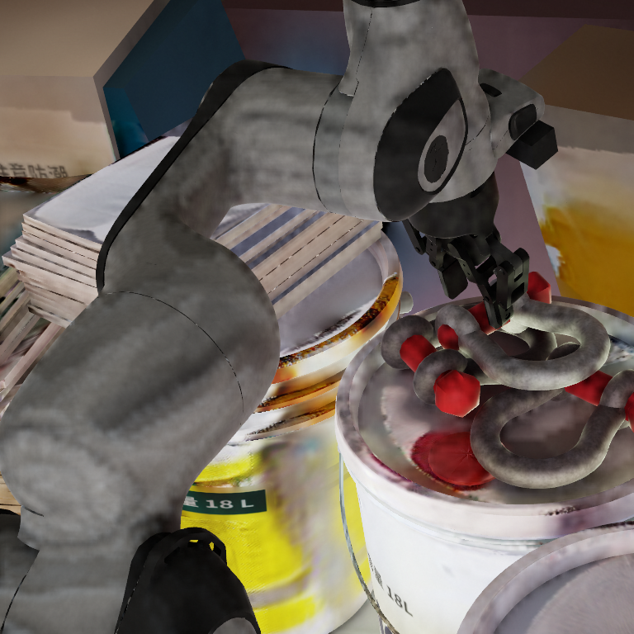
Query: How far into the scene is the shackle at (489, 355), counting from the camera?
Result: 1148 mm
Query: depth of the surface at (481, 494)
Result: 1092 mm
Query: As seen in the photo, which lies farther from the camera: the surface at (10, 184) or the surface at (165, 473)?
Result: the surface at (10, 184)
